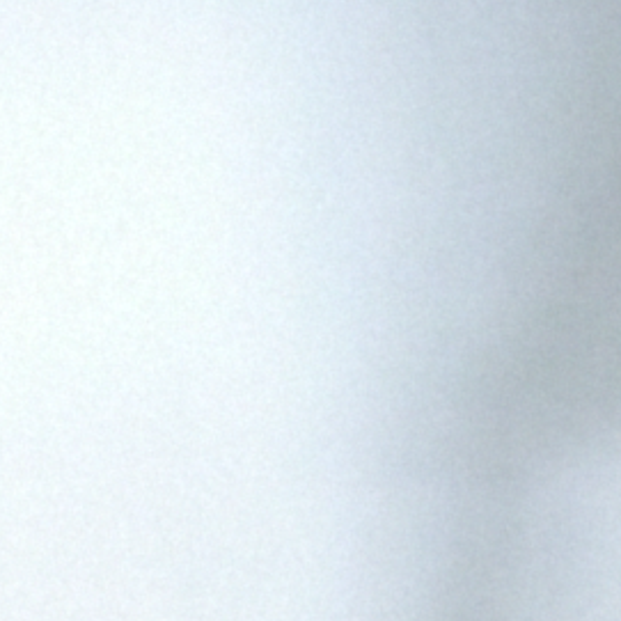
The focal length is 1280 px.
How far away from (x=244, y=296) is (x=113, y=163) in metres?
0.026

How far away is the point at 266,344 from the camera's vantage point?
0.180m

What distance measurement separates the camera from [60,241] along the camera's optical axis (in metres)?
0.173

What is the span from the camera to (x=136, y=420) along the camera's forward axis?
18.7cm

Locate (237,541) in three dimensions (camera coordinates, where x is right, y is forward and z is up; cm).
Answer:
(-1.1, 19.7, -3.4)

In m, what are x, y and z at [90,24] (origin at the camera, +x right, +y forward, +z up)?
(-0.028, 0.159, 0.036)

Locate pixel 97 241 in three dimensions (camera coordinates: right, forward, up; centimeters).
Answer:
(-2.9, 17.3, 0.9)

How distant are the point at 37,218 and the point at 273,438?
4.7cm

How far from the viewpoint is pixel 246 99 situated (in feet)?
0.535

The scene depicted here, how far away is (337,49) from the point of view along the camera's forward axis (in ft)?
0.524

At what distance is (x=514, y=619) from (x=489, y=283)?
58 millimetres

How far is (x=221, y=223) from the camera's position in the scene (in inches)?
6.76

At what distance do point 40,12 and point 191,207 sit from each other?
0.106 feet

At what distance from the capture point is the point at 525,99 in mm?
162

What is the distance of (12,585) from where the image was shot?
20.1cm

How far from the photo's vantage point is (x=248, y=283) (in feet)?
0.577
